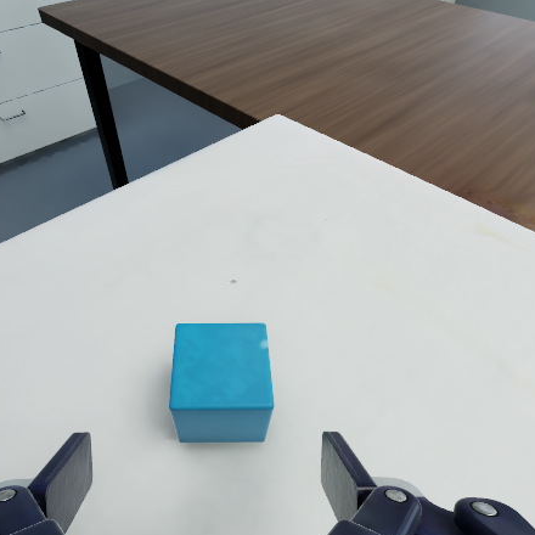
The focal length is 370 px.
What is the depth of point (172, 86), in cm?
60.9
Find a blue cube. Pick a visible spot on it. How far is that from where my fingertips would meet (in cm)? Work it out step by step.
Where the fingertips would meet: pixel (207, 441), depth ≈ 15.4 cm
Blue cube: pixel (229, 360), depth ≈ 18.8 cm
Forward = object depth - fingertip depth = 18.8 - 15.4 = 3.4 cm
Right of the fingertips ≈ 1.0 cm
Down from the fingertips ≈ -3.0 cm
Total distance = sqrt(forward^2 + right^2 + down^2) = sqrt(3.4^2 + 1.0^2 + (-3.0)^2) = 4.6 cm
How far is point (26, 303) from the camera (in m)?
0.276
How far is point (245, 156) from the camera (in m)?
0.398
